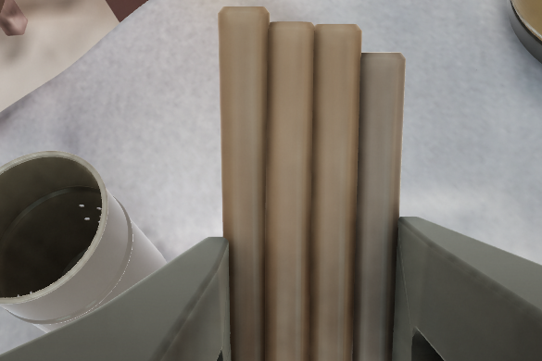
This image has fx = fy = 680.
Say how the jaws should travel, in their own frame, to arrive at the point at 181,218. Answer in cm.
left 6.4, then down 16.7, then forward 30.5
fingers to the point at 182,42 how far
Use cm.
44.8
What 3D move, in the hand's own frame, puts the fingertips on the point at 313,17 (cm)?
right 2.3, then down 6.8, then forward 42.5
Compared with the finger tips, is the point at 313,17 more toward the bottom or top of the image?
top
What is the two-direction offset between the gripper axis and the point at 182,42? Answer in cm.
left 7.4, then down 8.9
